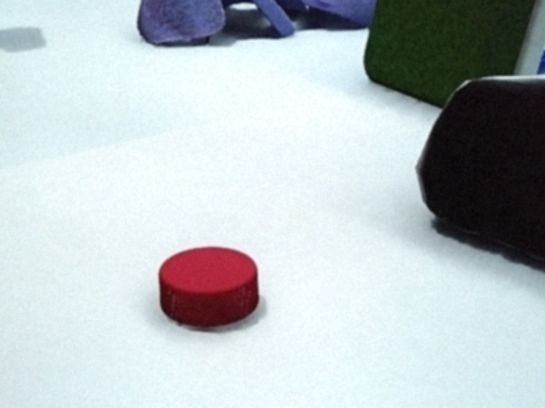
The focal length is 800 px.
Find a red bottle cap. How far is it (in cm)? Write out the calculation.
Pixel: (205, 289)
Opposite edges: (158, 286), (258, 286)
Span in the image = 258 - 158 = 100 px
True span ≈ 3.1 cm
Distance = focal length × true span / span in the image = 800 × 3.1 / 100 = 24.8 cm
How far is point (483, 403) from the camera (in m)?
0.208
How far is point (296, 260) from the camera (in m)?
0.280
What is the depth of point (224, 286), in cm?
23.8
